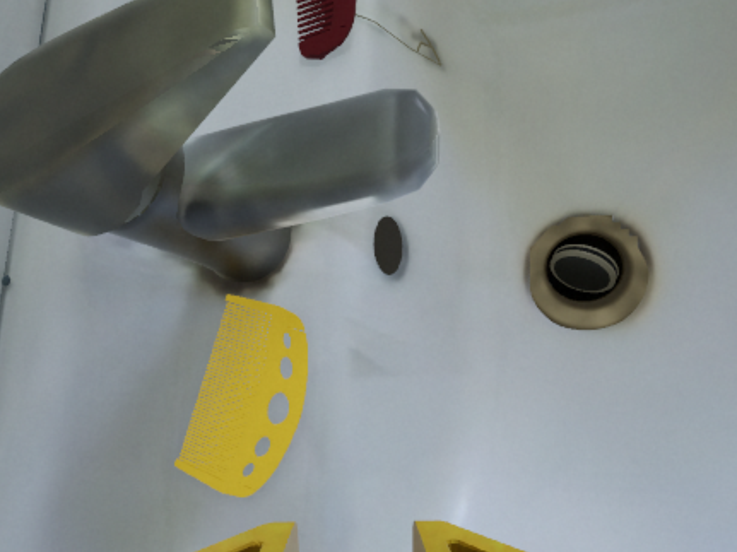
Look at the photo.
line length the yellow comb at <267, 381> to the dark red comb at <327, 38> (cm): 16.7
the brass sink drain at <611, 306> distance from viewpoint (cm): 30.9
camera range to the yellow comb at <267, 381> (cm): 24.1
more remote of the spot at pixel <240, 12> and the spot at pixel <43, 310>: spot at pixel <43, 310>
